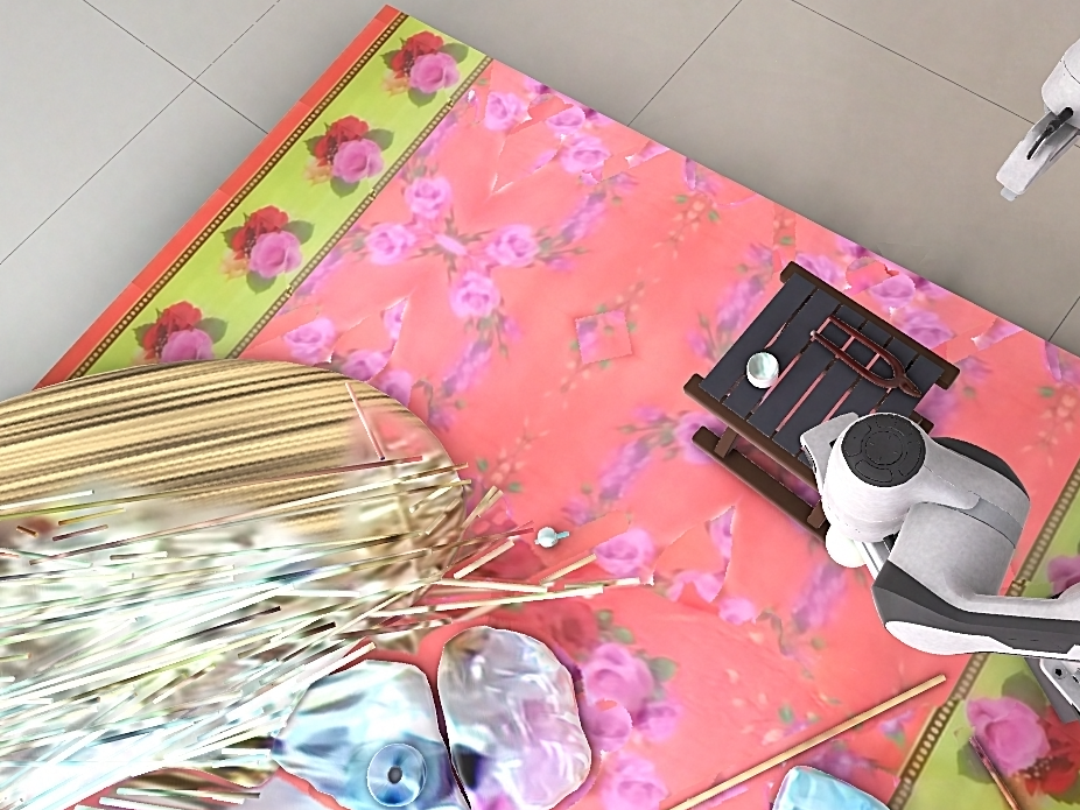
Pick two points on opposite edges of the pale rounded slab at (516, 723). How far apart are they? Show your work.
Actual size: about 18.3 cm
Opposite edges: (449, 741), (577, 708)
Size in pixels = sqrt((577 - 449)^2 + (741 - 708)^2) = 132 px
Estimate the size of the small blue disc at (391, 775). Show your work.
Actual size: about 8.1 cm
Opposite edges: (367, 775), (426, 775)
Size in pixels = 426 - 367 = 59 px
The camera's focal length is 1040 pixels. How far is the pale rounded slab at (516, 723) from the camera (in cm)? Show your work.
Depth = focal length * actual size / size in pixels = 1040 * 18.3 / 132 = 144.2 cm
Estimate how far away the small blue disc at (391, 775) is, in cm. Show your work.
Depth = focal length * actual size / size in pixels = 1040 * 8.1 / 59 = 142.8 cm
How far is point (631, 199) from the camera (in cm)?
180.7
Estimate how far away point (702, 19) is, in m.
1.954
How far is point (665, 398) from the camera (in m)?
1.645
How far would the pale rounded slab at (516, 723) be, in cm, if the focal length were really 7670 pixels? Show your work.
Depth = focal length * actual size / size in pixels = 7670 * 18.3 / 132 = 1063.3 cm
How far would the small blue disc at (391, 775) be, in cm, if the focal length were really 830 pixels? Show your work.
Depth = focal length * actual size / size in pixels = 830 * 8.1 / 59 = 113.9 cm
